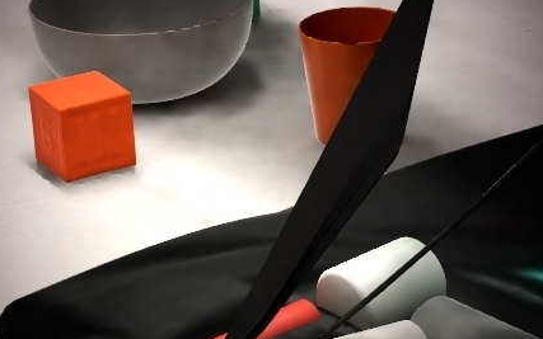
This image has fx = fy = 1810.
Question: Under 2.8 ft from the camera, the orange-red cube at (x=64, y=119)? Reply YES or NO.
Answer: NO

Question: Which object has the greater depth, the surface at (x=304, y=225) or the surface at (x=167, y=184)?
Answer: surface at (x=167, y=184)

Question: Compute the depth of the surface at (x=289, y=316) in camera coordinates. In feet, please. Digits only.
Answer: 2.9

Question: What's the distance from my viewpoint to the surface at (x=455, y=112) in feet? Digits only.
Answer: 4.3

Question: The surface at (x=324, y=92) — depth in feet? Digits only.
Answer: 4.1

